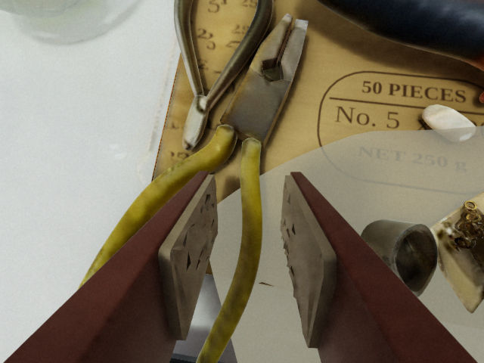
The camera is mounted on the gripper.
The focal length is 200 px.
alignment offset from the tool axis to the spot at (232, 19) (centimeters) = left 1, up 7
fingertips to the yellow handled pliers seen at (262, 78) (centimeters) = 5
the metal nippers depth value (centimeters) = 9
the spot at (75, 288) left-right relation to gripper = left
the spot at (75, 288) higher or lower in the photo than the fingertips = lower
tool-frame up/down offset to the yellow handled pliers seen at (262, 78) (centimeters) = up 4
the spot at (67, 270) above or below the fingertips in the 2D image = below
